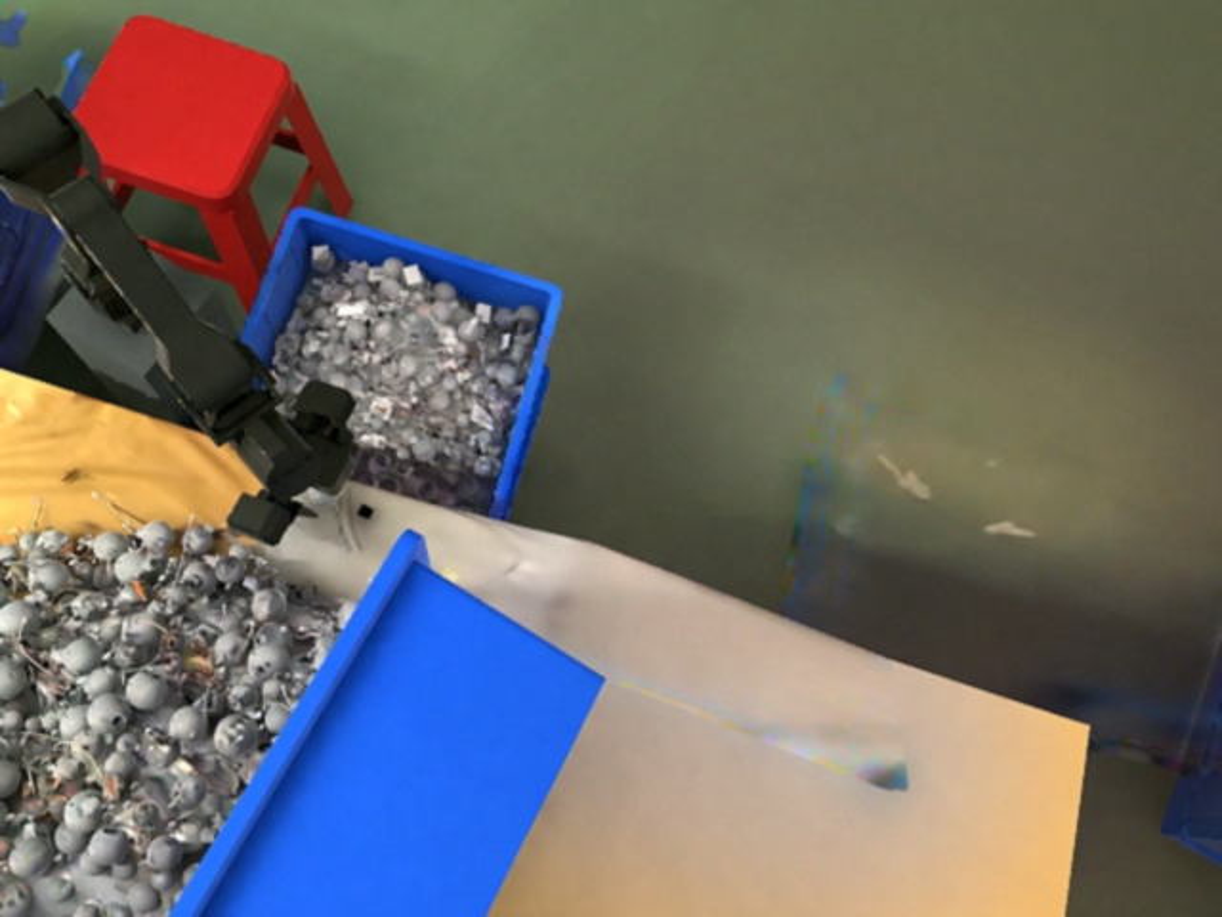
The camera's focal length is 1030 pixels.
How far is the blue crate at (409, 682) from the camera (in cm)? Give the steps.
Actual size ≈ 19.7 cm
Edges: (286, 720), (514, 859)
Size in pixels = √((514 − 286)² + (859 − 720)²) = 267 px
Depth = focal length × actual size ÷ size in pixels = 1030 × 19.7 ÷ 267 = 76.0 cm
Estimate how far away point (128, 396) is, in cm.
141.9
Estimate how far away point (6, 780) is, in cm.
93.6
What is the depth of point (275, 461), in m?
0.964
